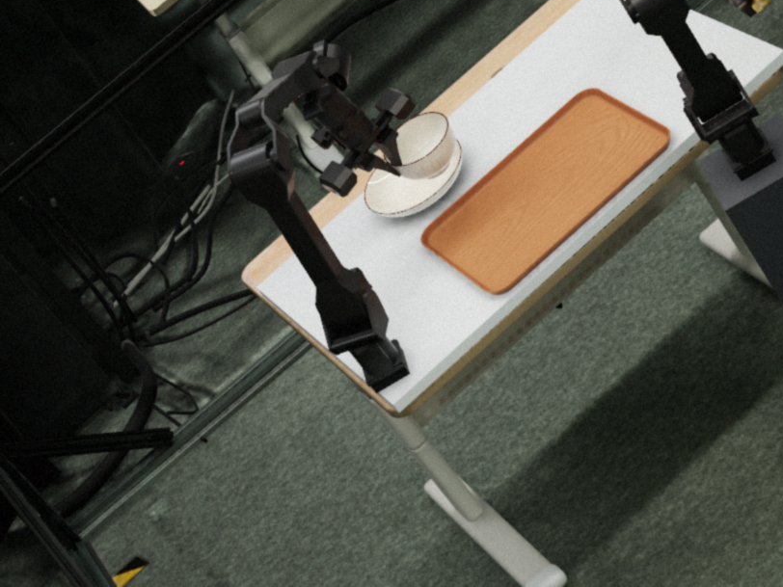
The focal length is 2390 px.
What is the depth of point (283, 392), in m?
4.795
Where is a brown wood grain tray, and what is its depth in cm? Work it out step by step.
Position in the image: (578, 145)
Edges: (456, 269), (635, 109)
Apparent size = sqrt((635 - 456)^2 + (269 - 109)^2) = 240 px
Actual size ≈ 37.5 cm
Depth = focal length * actual size / apparent size = 2390 * 37.5 / 240 = 373.4 cm
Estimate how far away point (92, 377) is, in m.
5.019
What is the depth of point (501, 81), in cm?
396.1
